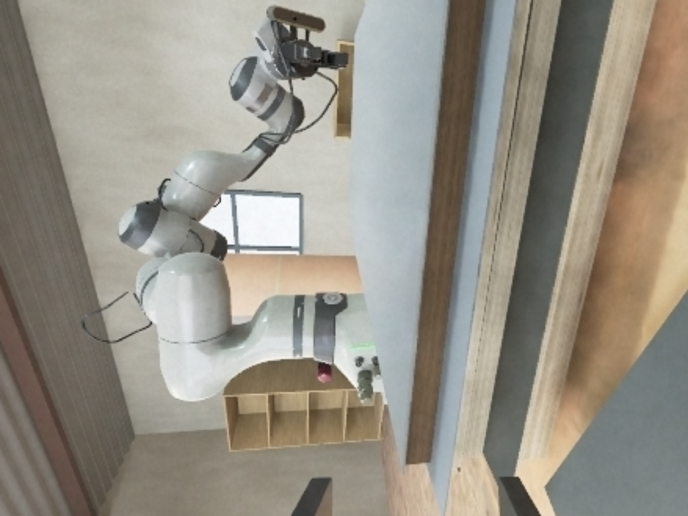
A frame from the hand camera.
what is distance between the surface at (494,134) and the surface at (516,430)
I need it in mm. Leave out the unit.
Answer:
153
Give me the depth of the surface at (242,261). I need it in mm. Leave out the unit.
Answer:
1727
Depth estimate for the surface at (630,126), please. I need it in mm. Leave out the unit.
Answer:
171
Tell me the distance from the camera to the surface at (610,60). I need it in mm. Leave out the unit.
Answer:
163
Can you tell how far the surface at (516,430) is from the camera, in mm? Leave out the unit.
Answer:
202
